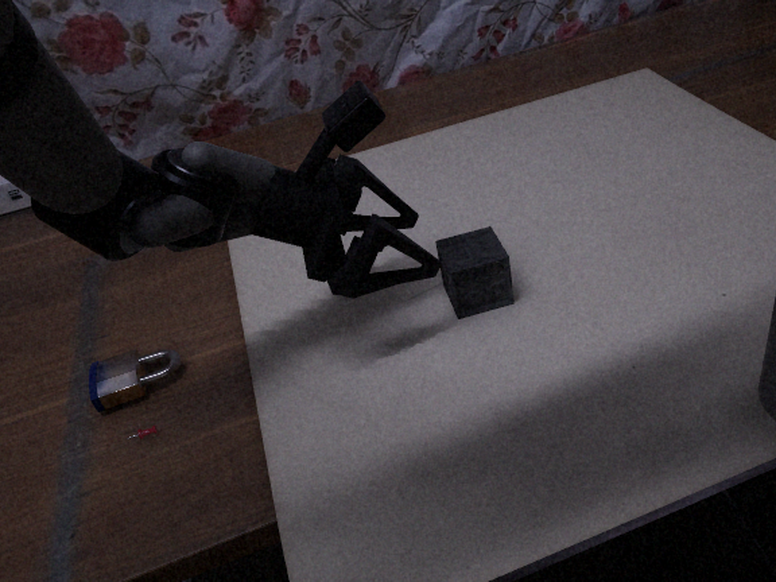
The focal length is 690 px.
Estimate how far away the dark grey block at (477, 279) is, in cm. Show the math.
Actual size ≈ 7.4 cm
Opposite edges: (466, 233), (486, 310)
Size in the image = √((486 - 466)² + (310 - 233)²) = 80 px
Distance from the camera = focal length · actual size / size in the image = 690 · 7.4 / 80 = 63.8 cm
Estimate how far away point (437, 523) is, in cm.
47.1
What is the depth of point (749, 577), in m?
1.293
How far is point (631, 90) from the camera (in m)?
0.947
